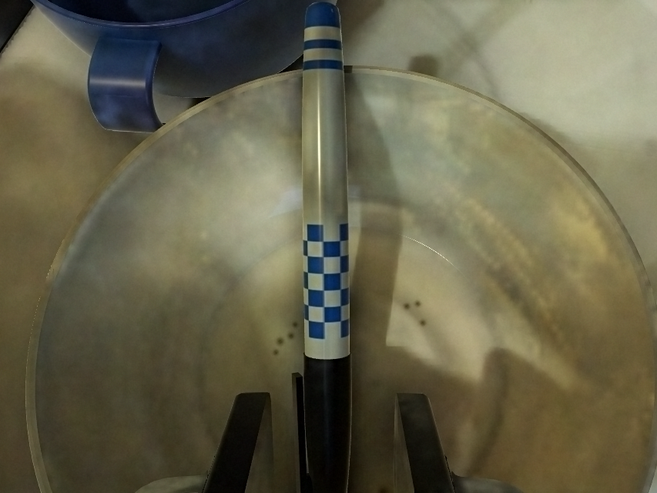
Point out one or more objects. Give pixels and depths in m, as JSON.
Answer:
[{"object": "marker pen", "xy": [334, 306], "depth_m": 0.173}]

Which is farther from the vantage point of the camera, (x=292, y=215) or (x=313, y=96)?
(x=292, y=215)

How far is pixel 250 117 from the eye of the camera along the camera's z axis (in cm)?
18.4

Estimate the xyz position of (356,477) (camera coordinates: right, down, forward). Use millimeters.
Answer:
(8, 62, 189)

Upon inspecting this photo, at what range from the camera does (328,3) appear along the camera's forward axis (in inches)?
6.60

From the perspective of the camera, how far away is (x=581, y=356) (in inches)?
6.83

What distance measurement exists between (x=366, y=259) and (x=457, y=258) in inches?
1.03

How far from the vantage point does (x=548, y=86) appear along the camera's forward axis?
226 millimetres

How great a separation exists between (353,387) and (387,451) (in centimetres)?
1.9

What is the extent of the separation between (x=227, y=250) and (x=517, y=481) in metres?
0.10

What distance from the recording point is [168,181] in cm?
18.6

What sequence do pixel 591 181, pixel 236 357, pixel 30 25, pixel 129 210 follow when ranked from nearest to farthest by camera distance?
pixel 591 181
pixel 129 210
pixel 236 357
pixel 30 25

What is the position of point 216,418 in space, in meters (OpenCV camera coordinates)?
(-0.031, 0.048, 0.197)

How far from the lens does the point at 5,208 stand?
0.769ft

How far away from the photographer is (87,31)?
0.20 metres

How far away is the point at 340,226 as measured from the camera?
6.77 inches

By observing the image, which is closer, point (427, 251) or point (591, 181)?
point (591, 181)

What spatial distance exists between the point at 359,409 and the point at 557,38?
0.14m
